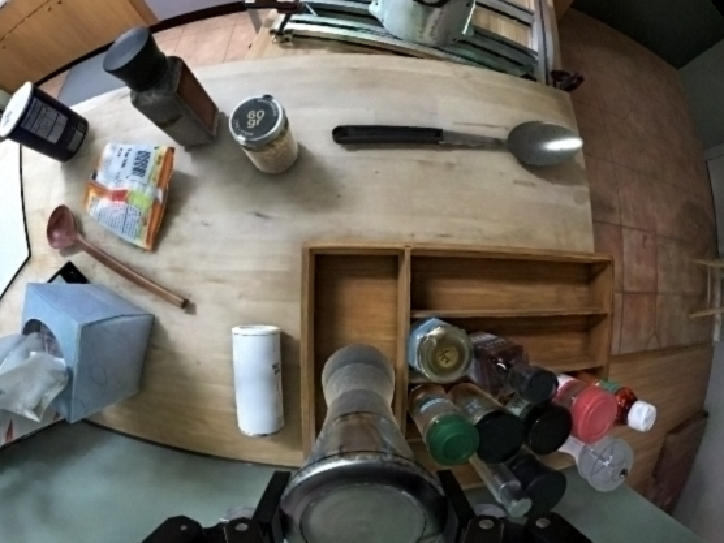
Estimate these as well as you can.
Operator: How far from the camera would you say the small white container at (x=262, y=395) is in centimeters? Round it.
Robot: 28 cm
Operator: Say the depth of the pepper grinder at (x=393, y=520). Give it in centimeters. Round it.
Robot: 9 cm
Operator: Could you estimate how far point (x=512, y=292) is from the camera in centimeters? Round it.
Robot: 33 cm
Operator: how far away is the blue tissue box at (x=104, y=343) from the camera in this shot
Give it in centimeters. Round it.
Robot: 24 cm
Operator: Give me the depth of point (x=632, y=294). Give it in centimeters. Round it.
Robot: 130 cm
